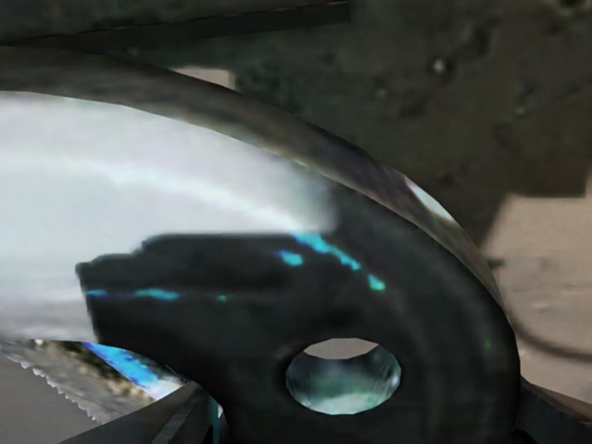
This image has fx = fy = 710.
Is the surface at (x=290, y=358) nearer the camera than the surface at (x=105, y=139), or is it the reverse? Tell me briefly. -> Looks like the surface at (x=105, y=139).
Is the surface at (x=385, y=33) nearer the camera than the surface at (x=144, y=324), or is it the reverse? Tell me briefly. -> Looks like the surface at (x=144, y=324).
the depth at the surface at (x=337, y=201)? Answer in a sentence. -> The depth is 0.115 m.
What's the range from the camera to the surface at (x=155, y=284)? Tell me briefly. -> Maybe 0.125 m.
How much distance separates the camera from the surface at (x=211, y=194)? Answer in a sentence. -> I'd say 0.114 m.
